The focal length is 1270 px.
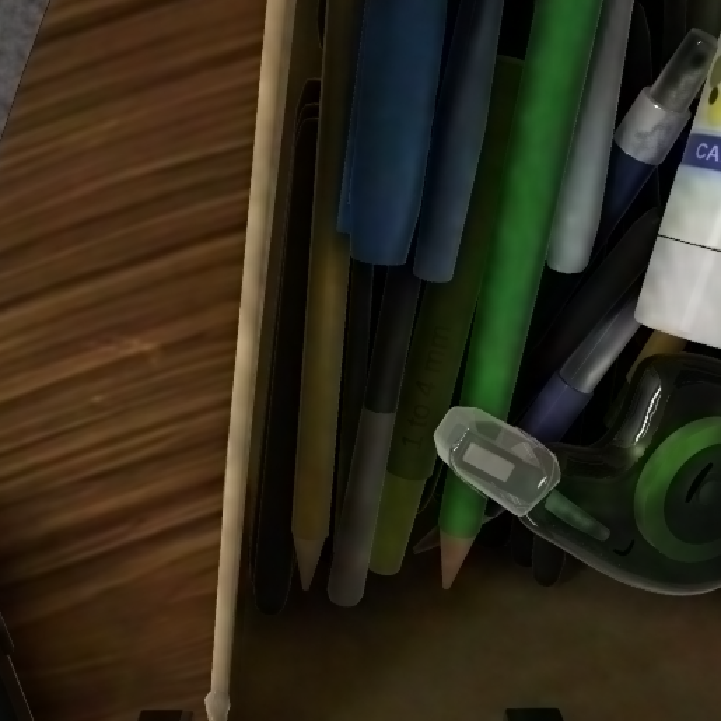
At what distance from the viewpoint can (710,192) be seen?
0.207m

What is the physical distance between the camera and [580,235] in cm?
22.5

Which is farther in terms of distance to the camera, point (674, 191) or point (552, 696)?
point (552, 696)

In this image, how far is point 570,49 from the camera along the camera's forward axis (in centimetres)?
20.8

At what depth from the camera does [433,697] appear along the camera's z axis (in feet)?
0.807

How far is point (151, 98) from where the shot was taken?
270 mm

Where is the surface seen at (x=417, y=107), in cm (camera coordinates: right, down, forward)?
(0.9, -4.2, 21.0)

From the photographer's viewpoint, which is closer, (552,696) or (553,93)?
(553,93)

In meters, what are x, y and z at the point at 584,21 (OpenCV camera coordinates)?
(0.036, -0.054, 0.206)

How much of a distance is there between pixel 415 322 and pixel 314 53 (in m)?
0.063

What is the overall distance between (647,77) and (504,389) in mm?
61

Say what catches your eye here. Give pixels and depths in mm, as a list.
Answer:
- correction tape dispenser (695,426): 247 mm

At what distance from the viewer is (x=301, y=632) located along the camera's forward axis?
25.9 cm

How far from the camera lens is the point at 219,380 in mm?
300

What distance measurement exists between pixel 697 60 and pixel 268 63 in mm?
85

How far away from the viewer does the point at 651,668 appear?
0.856 feet

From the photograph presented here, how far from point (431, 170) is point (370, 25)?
27 mm

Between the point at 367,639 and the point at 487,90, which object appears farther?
the point at 367,639
